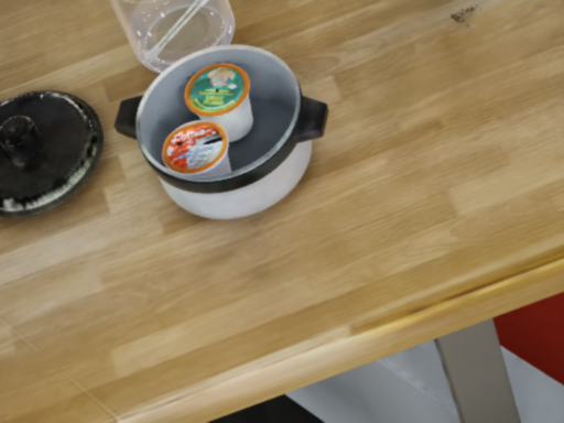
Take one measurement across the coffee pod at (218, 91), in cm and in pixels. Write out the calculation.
True size ≈ 5.7 cm
Opposite edges: (198, 71), (252, 124)
Size in the image = √((252 − 198)² + (124 − 71)²) = 76 px
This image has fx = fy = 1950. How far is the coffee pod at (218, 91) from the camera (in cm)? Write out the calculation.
Distance = focal length × true size / size in the image = 1950 × 5.7 / 76 = 146.2 cm
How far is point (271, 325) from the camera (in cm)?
138.9
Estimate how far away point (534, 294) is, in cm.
138.7
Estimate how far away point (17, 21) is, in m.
1.623
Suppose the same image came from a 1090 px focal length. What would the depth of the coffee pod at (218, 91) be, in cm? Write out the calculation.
Distance = focal length × true size / size in the image = 1090 × 5.7 / 76 = 81.8 cm
